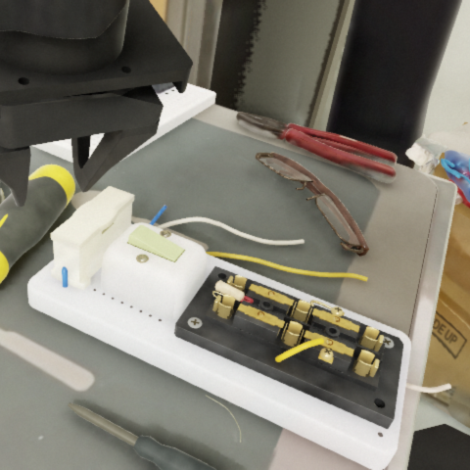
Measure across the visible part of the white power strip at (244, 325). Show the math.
Real size ≈ 20.4 cm
Opposite edges: (82, 248), (403, 401)
Size in pixels = √((403 − 82)² + (401 − 248)²) = 356 px
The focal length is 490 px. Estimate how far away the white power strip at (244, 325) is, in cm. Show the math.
Distance = focal length × real size ÷ size in pixels = 490 × 20.4 ÷ 356 = 28.1 cm
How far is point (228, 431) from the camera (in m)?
0.262
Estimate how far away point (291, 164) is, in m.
0.465
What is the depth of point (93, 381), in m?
0.275
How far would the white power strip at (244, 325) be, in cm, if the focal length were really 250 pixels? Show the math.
Distance = focal length × real size ÷ size in pixels = 250 × 20.4 ÷ 356 = 14.3 cm
